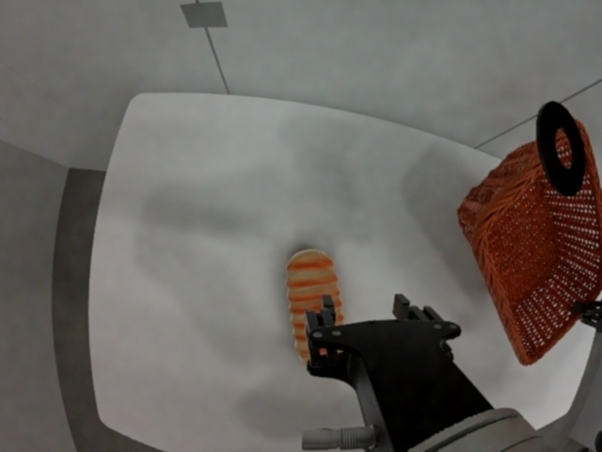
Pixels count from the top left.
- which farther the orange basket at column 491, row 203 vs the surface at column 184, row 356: The surface at column 184, row 356
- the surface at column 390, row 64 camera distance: 22.8 cm
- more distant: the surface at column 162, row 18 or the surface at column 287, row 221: The surface at column 287, row 221
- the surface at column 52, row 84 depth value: 26.3 cm
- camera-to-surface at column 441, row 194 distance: 34.3 cm
